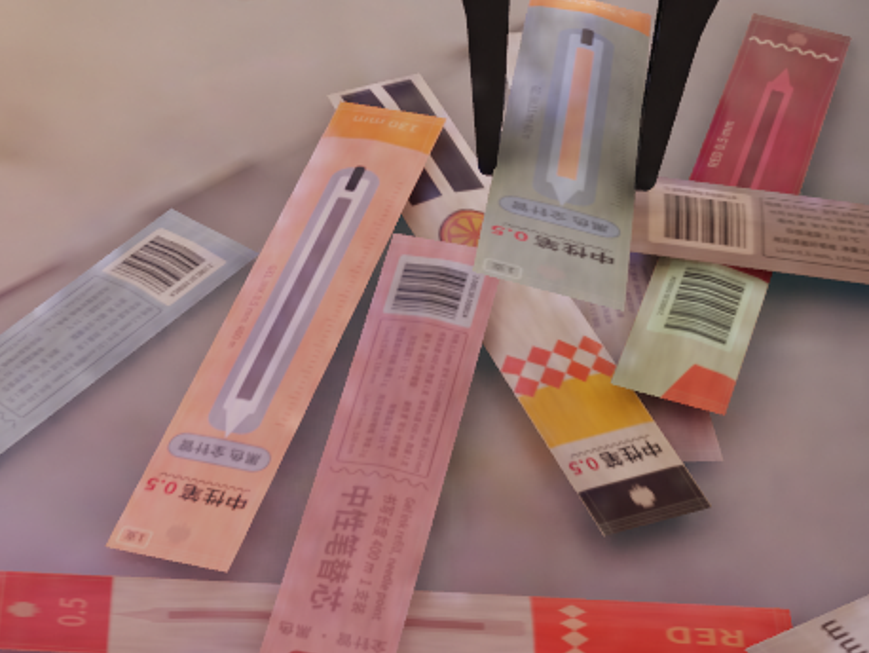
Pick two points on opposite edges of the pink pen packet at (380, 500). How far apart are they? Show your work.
Actual size ≈ 2.8 cm
Endpoints: (314, 482), (434, 515)
Apparent size = √((434 − 314)² + (515 − 482)²) = 124 px
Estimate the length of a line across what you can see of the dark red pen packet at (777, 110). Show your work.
Actual size ≈ 2.7 cm
Endpoints: (722, 92), (821, 125)
Apparent size = √((821 − 722)² + (125 − 92)²) = 104 px
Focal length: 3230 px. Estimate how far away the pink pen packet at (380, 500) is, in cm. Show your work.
Distance = focal length × actual size / apparent size = 3230 × 2.8 / 124 = 72.9 cm
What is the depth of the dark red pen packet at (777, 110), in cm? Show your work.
Distance = focal length × actual size / apparent size = 3230 × 2.7 / 104 = 83.9 cm
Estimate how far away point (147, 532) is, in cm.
71.6
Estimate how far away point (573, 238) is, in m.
0.616
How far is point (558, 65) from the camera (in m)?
0.700
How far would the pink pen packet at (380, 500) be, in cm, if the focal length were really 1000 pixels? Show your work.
Distance = focal length × actual size / apparent size = 1000 × 2.8 / 124 = 22.6 cm
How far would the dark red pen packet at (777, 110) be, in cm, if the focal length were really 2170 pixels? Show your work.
Distance = focal length × actual size / apparent size = 2170 × 2.7 / 104 = 56.3 cm
